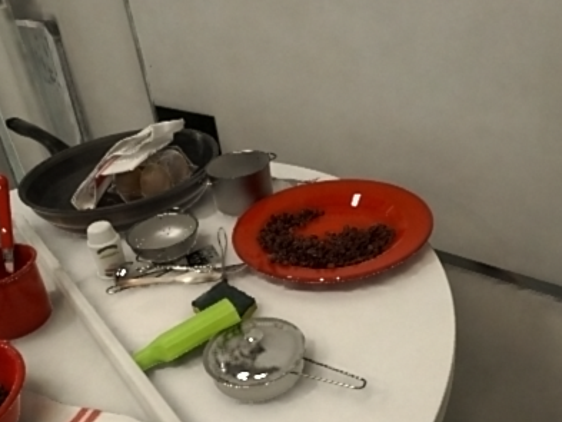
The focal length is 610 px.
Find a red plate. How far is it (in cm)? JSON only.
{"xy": [342, 202], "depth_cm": 85.8}
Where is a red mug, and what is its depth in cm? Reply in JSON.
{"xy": [3, 319], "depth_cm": 66.3}
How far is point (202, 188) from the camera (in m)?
0.921
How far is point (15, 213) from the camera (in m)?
0.911
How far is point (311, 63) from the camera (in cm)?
102.2
